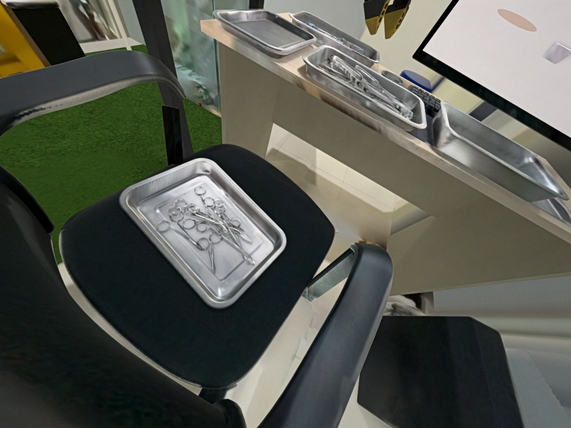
Is the camera closer to the silver scissors tray at (159, 189) than to the silver metal tray at (271, 29)?
Answer:
Yes
Of the spot at pixel (283, 24) and the spot at pixel (50, 154), which is a longer way from the camera?
Answer:
The more distant is the spot at pixel (50, 154).
From where the camera stands, is the spot at pixel (453, 2) or the spot at pixel (120, 368) closer?
Answer:
It's the spot at pixel (120, 368).
How far away from the viewer does the spot at pixel (308, 234) sit?
Answer:
47.9 cm or so.
Which has more distance from the camera: the spot at pixel (377, 112) or the spot at pixel (440, 376)?
Answer:
Farther: the spot at pixel (440, 376)
Tell me the distance between the spot at pixel (120, 368) and the silver metal tray at (271, 29).
Answer:
Just about 74.2 cm.
